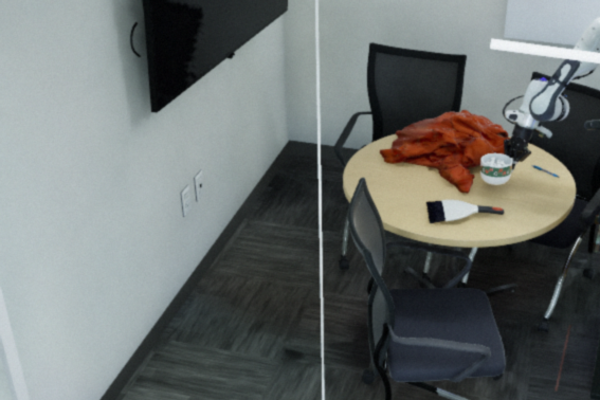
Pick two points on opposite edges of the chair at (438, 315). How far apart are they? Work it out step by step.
True size ≈ 45.8 cm
Edge pixels: (367, 321), (491, 311)
Apparent size = √((491 − 367)² + (321 − 311)²) = 124 px
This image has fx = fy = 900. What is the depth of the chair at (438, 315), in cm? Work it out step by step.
Depth = focal length × true size ÷ apparent size = 900 × 45.8 ÷ 124 = 332.4 cm
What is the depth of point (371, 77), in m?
4.209
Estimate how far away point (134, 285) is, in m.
3.490
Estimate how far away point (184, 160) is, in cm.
377.0
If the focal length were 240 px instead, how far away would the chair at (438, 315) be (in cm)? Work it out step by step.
Depth = focal length × true size ÷ apparent size = 240 × 45.8 ÷ 124 = 88.6 cm
